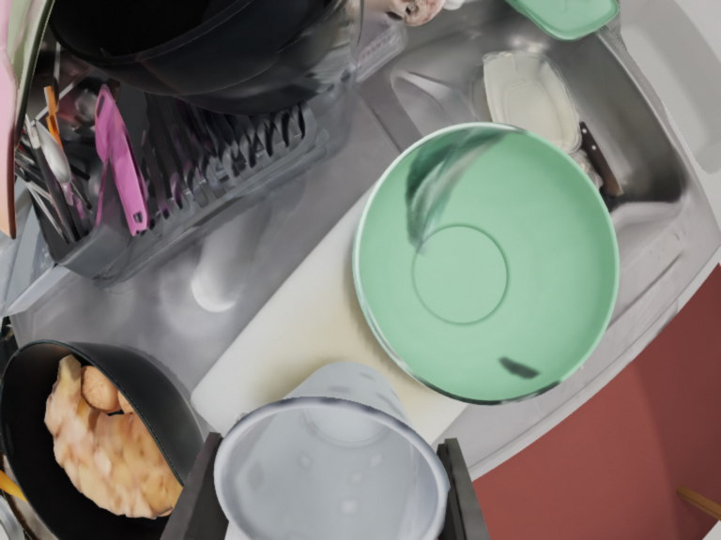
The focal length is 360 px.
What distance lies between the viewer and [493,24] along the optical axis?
328 millimetres

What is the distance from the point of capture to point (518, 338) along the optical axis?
25.9cm

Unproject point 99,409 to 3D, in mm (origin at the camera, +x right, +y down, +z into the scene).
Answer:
(-245, 130, 252)

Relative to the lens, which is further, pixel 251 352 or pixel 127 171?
pixel 251 352

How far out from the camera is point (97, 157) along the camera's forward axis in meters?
0.283

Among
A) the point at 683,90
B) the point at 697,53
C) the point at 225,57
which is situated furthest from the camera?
the point at 683,90

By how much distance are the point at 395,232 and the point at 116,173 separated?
228 mm

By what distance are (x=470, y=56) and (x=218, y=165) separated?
0.331 m

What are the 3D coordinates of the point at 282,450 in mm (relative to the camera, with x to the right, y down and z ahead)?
(-34, 79, 139)

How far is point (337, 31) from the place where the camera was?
19.2 centimetres

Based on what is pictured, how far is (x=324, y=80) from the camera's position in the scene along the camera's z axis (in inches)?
9.58

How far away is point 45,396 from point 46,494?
102 millimetres

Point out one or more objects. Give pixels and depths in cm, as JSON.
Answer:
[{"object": "mint green bowl", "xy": [448, 228], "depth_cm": 27.5}]

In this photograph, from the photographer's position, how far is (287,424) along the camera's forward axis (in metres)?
0.153

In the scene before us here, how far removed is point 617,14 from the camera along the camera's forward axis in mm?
316

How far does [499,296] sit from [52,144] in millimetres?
331

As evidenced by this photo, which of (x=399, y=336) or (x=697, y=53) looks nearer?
(x=399, y=336)

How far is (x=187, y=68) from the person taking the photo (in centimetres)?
15.2
